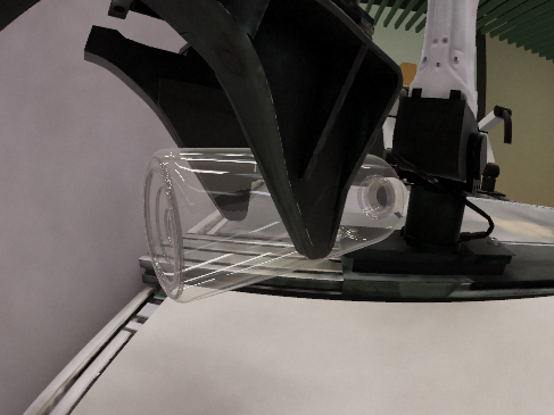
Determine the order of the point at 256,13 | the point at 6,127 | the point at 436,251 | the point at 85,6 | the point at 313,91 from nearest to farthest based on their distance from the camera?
the point at 256,13 → the point at 313,91 → the point at 6,127 → the point at 85,6 → the point at 436,251

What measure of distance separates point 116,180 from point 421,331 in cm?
28.5

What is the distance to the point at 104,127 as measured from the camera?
8.34 inches

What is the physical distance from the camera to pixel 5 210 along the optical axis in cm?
12.0

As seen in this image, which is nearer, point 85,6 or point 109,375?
point 109,375

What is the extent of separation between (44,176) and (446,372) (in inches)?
11.39

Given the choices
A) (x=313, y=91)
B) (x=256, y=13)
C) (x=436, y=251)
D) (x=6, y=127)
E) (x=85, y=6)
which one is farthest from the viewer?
(x=436, y=251)

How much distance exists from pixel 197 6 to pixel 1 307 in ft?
0.643

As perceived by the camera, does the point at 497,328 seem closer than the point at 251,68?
No

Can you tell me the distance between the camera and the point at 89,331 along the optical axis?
0.638ft

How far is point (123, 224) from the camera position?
0.254m

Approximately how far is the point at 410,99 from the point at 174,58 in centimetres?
20.8

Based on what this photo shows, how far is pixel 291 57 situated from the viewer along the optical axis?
0.257ft

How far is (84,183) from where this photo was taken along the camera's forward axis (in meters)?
0.196

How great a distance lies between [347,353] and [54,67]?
27.6 cm

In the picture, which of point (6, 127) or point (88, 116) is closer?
point (6, 127)

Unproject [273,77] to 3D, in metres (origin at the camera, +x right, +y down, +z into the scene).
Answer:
(-0.002, -0.037, 0.077)

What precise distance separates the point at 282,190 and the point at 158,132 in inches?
10.76

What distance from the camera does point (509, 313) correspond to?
0.570ft

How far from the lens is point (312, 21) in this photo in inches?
2.73

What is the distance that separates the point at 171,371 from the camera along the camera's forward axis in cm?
13.6

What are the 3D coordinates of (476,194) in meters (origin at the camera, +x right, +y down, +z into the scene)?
(0.696, -0.051, 0.831)

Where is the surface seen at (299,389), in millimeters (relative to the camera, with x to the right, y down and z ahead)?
(10, 96, 129)
